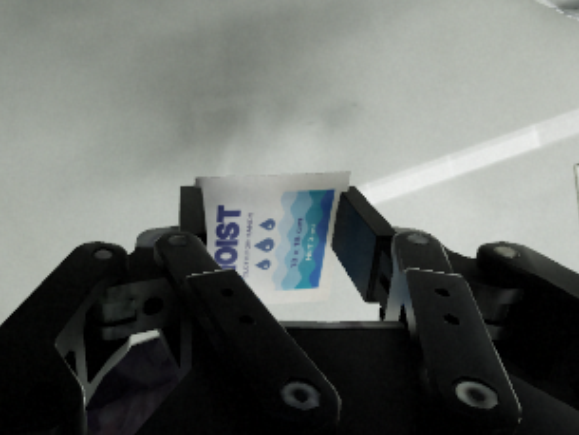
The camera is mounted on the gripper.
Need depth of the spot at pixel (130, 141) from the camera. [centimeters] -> 20.9 centimeters
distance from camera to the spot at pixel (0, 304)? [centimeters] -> 23.0 centimeters
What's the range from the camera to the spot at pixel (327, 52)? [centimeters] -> 21.0 centimeters
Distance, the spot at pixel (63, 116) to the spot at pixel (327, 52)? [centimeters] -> 11.5 centimeters
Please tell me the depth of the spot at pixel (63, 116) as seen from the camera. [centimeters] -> 19.7 centimeters
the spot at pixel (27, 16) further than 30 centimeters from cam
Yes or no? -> no
